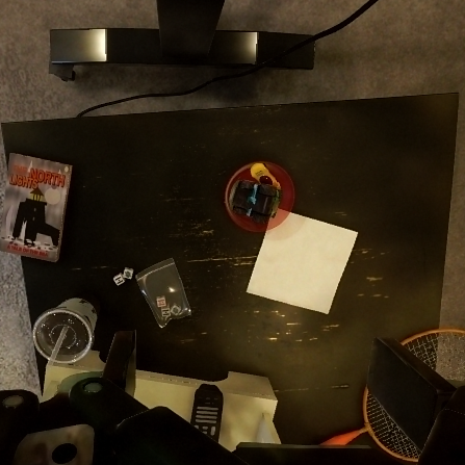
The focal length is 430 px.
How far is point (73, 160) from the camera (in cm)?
75.3
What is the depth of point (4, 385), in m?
1.27
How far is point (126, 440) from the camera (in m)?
0.09
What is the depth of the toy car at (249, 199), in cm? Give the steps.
Actual span: about 8.6 cm
Edge pixels: (230, 195), (277, 207)
Apparent span = sqrt((277 - 230)^2 + (207 - 195)^2) = 49 px
Distance from the camera = focal length * actual span / apparent span = 430 * 8.6 / 49 = 75.5 cm
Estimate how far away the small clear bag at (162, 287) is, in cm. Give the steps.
Actual span: about 10.9 cm
Edge pixels: (152, 265), (177, 318)
Apparent span = sqrt((177 - 152)^2 + (318 - 265)^2) = 59 px
Distance from the camera = focal length * actual span / apparent span = 430 * 10.9 / 59 = 79.4 cm
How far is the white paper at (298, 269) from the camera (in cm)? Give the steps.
Actual span: about 16.6 cm
Edge pixels: (288, 303), (315, 219)
Apparent span = sqrt((315 - 288)^2 + (303 - 219)^2) = 88 px
Distance from the camera = focal length * actual span / apparent span = 430 * 16.6 / 88 = 81.1 cm
